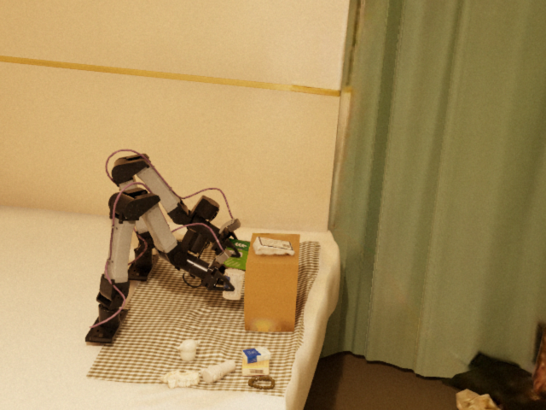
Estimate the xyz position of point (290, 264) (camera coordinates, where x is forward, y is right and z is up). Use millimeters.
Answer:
(2631, 53, -179)

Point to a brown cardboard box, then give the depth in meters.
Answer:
[265,282], 2.651 meters

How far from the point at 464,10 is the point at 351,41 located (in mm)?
428

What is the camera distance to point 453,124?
328.9 cm

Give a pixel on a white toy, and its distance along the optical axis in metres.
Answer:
(190, 347), 2.515 metres

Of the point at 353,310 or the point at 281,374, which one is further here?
the point at 353,310

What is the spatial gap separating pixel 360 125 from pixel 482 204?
1.856ft

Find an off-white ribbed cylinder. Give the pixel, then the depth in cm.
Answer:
[217, 373], 240.5 cm

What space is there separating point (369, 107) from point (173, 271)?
1011 mm

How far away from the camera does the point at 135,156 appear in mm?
2974

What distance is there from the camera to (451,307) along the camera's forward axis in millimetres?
3536

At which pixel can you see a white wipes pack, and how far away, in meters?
[278, 246], 2.687 meters

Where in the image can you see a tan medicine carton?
(249, 369)

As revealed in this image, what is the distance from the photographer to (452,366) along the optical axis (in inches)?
143.00

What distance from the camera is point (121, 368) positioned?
2.470 meters

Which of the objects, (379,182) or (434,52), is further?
(379,182)

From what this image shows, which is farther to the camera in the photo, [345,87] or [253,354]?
[345,87]

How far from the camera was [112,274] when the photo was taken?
8.494 ft

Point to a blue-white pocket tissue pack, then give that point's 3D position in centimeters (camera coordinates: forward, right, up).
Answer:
(262, 356), at (246.3, -3.0, -42.9)

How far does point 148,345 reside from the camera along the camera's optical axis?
260.2 centimetres

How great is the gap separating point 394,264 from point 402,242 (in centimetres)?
10.6

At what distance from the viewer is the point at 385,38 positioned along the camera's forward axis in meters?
3.313

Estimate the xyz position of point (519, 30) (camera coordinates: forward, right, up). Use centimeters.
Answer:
(314.9, 89.5, 63.2)
